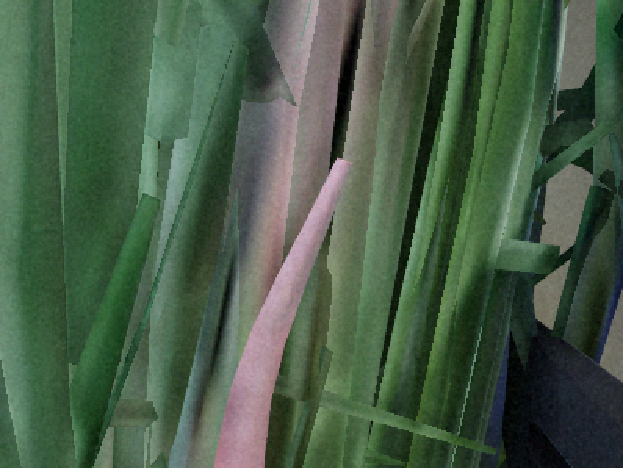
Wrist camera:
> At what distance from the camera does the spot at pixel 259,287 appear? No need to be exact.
approximately 8 cm
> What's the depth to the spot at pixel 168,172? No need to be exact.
approximately 8 cm
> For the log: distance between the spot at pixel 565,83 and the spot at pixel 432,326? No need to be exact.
approximately 5 cm
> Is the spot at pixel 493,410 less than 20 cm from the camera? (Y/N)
Y
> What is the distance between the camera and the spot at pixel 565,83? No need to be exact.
approximately 12 cm
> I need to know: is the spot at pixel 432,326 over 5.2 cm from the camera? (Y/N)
Y
